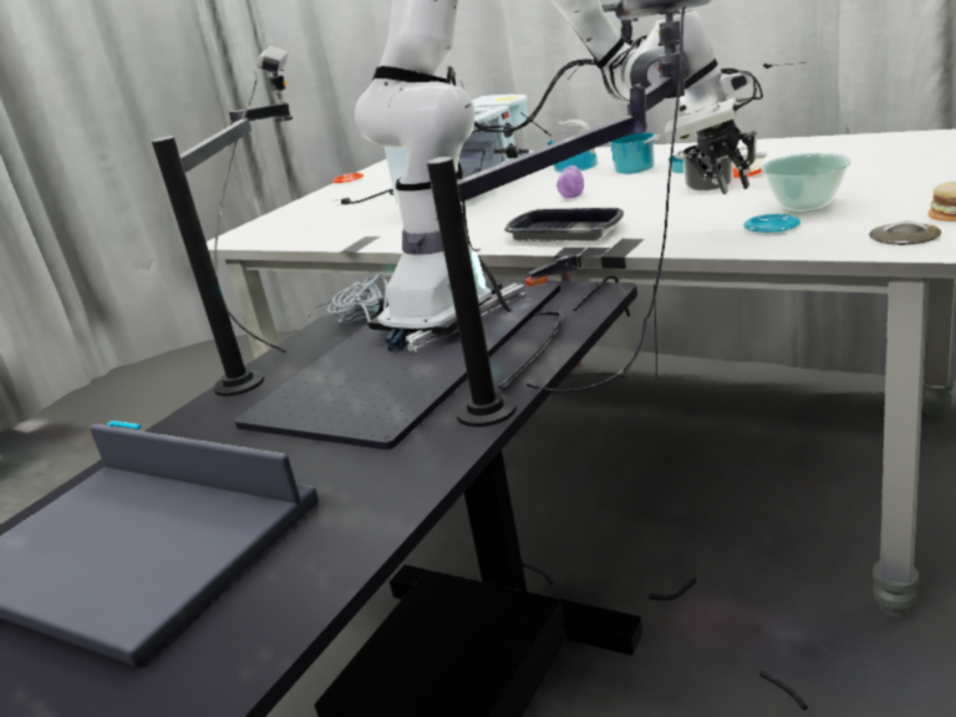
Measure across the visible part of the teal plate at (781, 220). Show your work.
True size ≈ 10.5 cm
Opposite edges: (743, 223), (800, 223)
Apparent size = 800 − 743 = 57 px
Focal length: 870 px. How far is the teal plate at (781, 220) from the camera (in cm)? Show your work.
Distance = focal length × true size ÷ apparent size = 870 × 10.5 ÷ 57 = 160.3 cm
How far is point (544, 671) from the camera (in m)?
1.698
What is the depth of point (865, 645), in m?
1.713
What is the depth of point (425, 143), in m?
1.445
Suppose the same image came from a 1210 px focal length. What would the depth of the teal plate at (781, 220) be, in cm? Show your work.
Distance = focal length × true size ÷ apparent size = 1210 × 10.5 ÷ 57 = 222.9 cm
